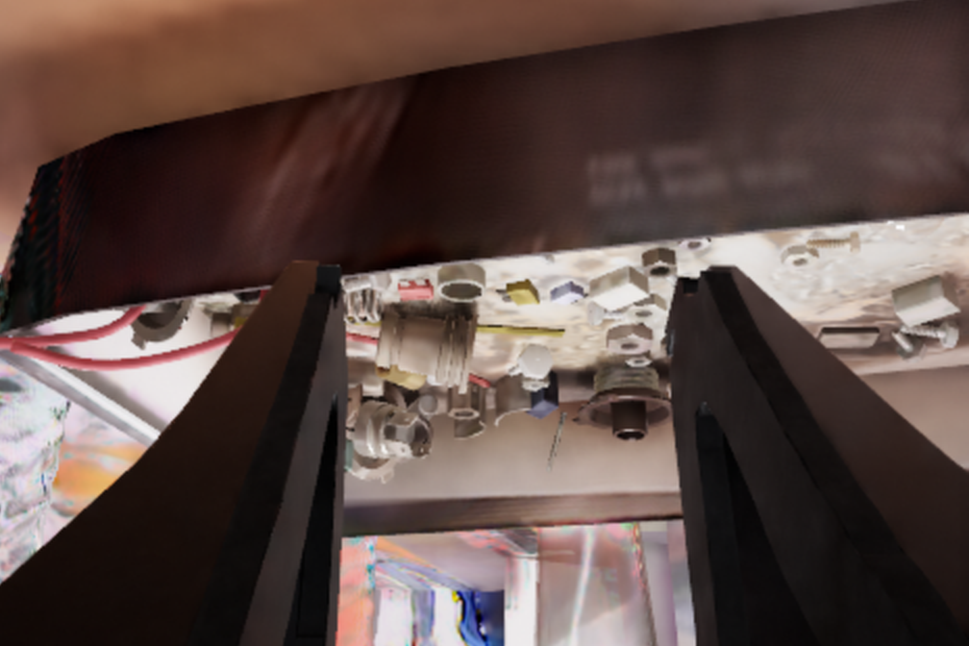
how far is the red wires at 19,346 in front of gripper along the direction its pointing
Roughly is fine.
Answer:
11 centimetres along the approach axis.
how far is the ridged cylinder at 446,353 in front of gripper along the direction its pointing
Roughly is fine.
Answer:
19 centimetres along the approach axis.
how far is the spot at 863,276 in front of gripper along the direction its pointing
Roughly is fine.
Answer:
19 centimetres along the approach axis.
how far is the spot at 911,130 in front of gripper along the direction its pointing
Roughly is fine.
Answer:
12 centimetres along the approach axis.
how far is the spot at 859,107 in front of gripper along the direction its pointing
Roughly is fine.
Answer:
12 centimetres along the approach axis.
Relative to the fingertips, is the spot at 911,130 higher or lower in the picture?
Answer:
The spot at 911,130 is higher in the picture.
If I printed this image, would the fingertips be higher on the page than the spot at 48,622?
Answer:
Yes.
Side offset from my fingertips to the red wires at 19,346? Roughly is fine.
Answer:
Roughly 11 centimetres left for the red wires at 19,346.
